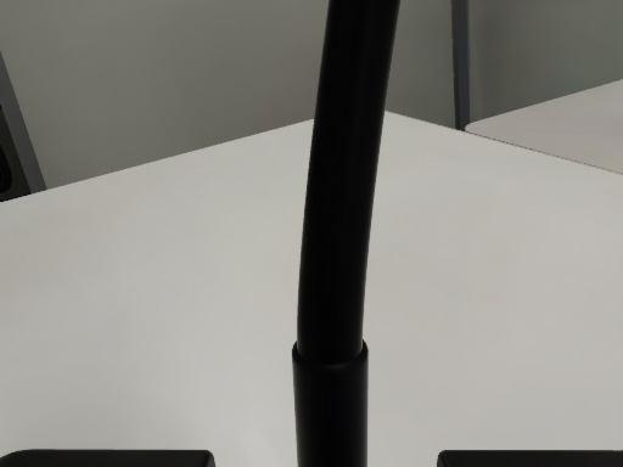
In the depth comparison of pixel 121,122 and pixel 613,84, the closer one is pixel 613,84.
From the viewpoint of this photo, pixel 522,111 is 69.9 cm away.
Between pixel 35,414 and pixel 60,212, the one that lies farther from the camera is pixel 60,212.
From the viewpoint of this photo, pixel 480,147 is 60.3 cm away.
